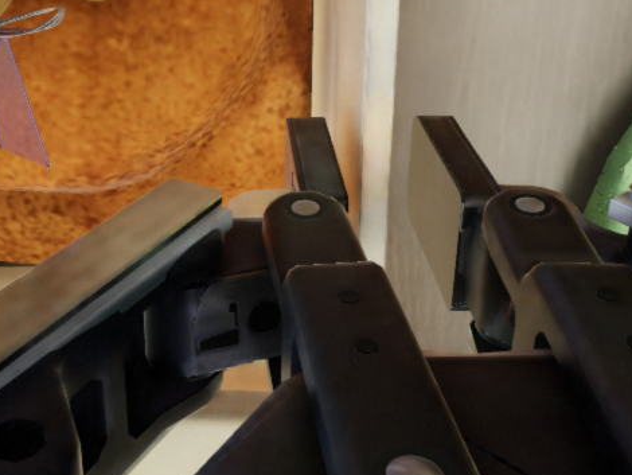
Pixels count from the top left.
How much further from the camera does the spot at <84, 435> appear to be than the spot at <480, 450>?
about 0.02 metres
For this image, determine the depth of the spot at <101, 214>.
about 0.21 metres
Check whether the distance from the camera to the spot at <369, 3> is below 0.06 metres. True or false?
false
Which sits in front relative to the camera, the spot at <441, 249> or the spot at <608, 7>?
the spot at <441, 249>
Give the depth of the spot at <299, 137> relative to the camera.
about 0.16 metres
